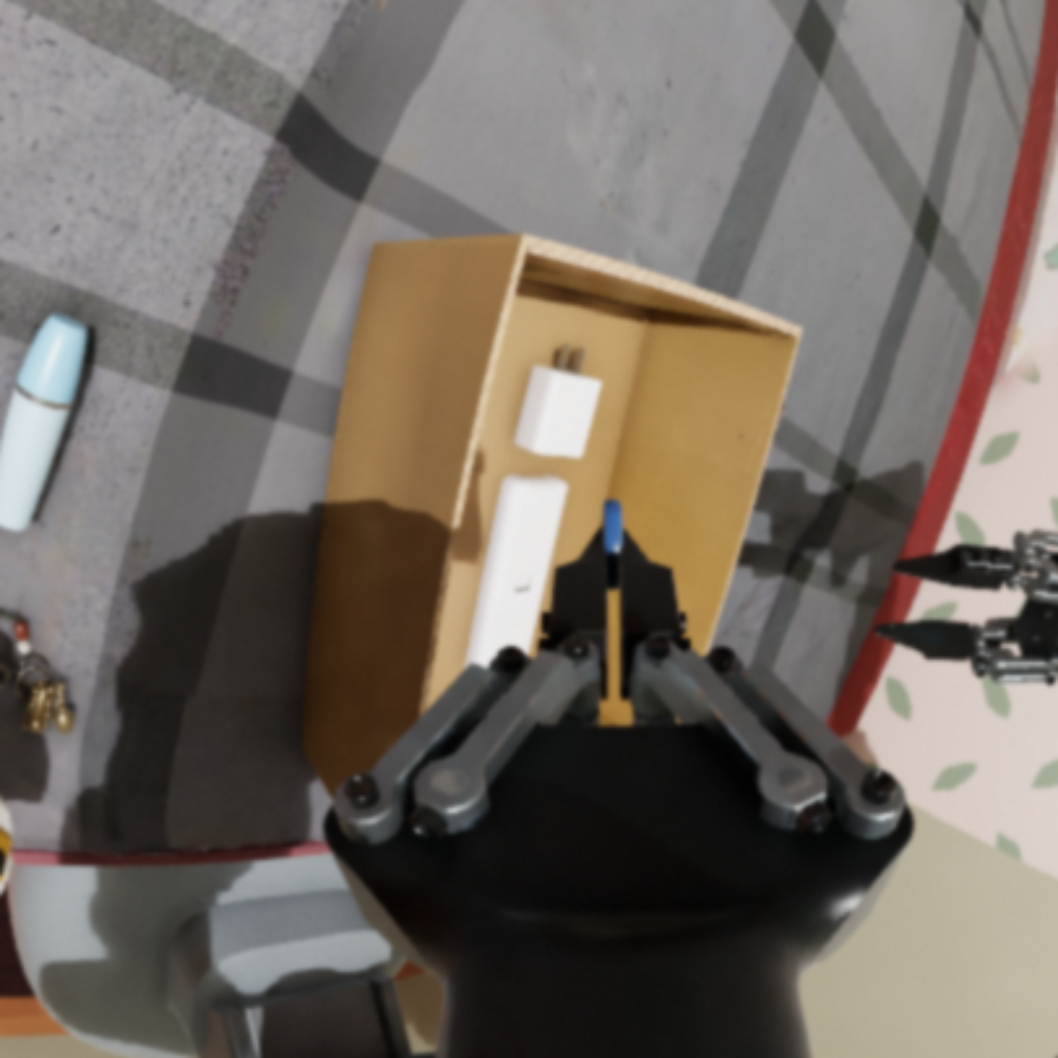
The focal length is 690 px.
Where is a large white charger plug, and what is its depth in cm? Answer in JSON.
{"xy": [548, 413], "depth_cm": 38.5}
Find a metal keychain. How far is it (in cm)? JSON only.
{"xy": [63, 725], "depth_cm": 24.3}
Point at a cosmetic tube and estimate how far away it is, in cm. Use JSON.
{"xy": [45, 420], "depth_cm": 20.6}
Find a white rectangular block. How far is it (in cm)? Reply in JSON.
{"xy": [514, 543], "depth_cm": 41.0}
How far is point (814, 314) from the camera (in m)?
0.616
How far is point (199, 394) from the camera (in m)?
0.273
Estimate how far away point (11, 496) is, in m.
0.204
